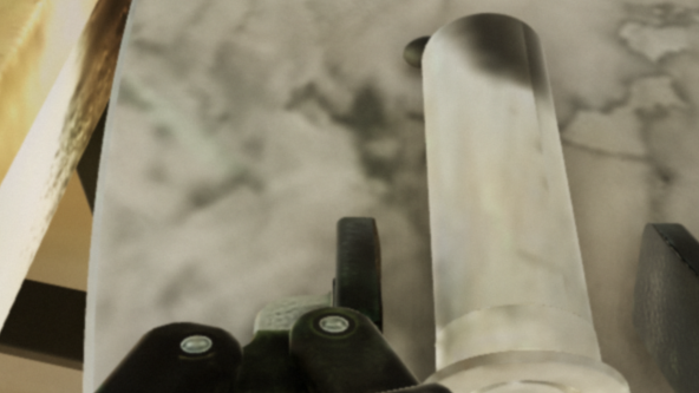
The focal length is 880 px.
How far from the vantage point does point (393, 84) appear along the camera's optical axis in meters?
0.21

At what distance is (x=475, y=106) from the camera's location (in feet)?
0.57

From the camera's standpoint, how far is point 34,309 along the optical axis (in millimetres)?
837

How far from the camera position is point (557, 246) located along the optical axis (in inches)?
6.12

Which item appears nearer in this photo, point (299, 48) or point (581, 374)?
point (581, 374)

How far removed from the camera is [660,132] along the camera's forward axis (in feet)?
0.68

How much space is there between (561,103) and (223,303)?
93mm

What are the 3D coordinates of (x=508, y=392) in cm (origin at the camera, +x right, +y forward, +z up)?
(2.6, 14.7, -3.2)

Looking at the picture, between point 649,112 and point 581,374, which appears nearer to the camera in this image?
point 581,374

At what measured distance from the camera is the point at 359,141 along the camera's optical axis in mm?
202

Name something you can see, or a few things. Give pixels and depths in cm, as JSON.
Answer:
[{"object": "whitish cylindrical container", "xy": [510, 301], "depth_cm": 14.7}]

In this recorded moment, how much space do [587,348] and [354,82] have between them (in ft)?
0.30

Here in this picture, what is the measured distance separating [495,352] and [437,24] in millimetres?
109

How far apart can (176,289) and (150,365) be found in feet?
0.23

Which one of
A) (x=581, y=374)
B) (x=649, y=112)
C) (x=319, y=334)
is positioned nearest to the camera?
(x=319, y=334)

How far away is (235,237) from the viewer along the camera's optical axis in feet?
0.61

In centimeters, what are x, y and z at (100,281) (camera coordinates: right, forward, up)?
(-5.1, 18.1, -1.7)

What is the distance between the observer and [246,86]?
0.691ft
